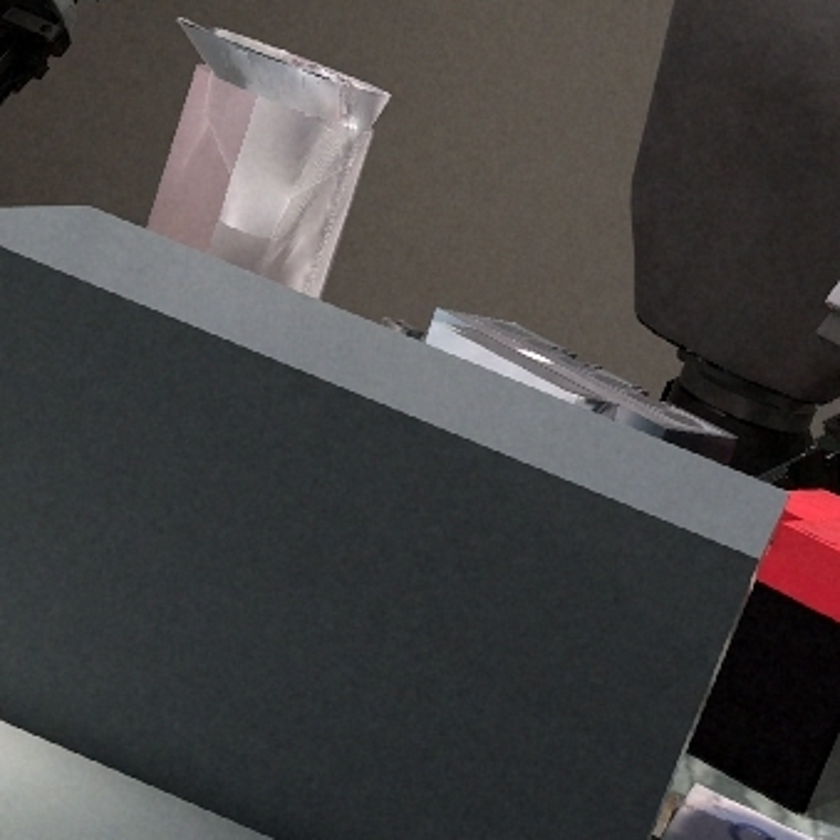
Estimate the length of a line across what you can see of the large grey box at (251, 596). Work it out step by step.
Actual span ≈ 13.7 cm
Edge pixels: (171, 794), (365, 320)
Span in the image = √((365 − 171)² + (794 − 320)²) = 512 px
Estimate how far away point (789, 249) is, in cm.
108.5
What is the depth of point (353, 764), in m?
0.474
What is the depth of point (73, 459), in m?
0.473
